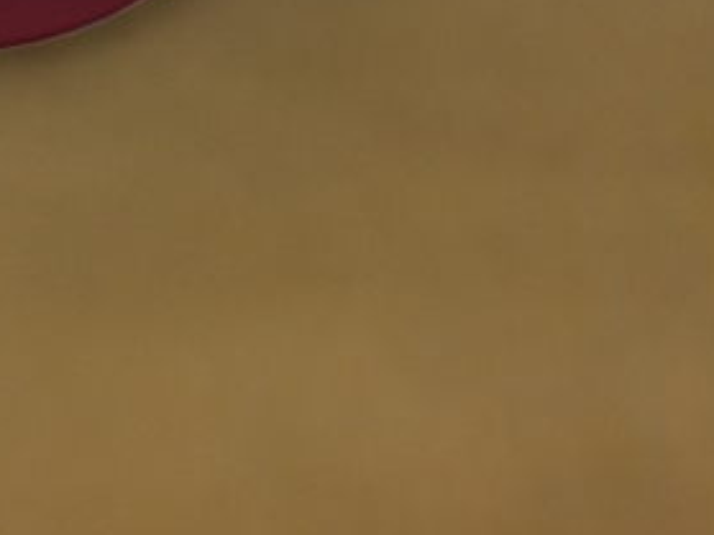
Please tell me the depth of pixel x=218, y=113 as seen from the camera.
(1) 0.248 m (2) 0.431 m
Answer:
1
Tell me how far into the scene pixel x=142, y=300 sits, measured from the camera.
(1) 0.241 m (2) 0.599 m (3) 0.380 m
Answer:
1
Under 0.33 m from the camera, pixel x=313, y=510?
(1) Yes (2) No
Answer:
1
How far is pixel x=193, y=144 from where the picture was taken?
(1) 0.247 m (2) 0.053 m (3) 0.534 m (4) 0.114 m
Answer:
1
Camera distance of pixel x=111, y=239?
(1) 0.425 m (2) 0.242 m (3) 0.138 m
Answer:
2
If I'm looking through this camera, how far away is pixel x=65, y=6?
(1) 0.244 m (2) 0.122 m
Answer:
1
please estimate depth for pixel x=628, y=236
(1) 0.252 m (2) 0.121 m
Answer:
1
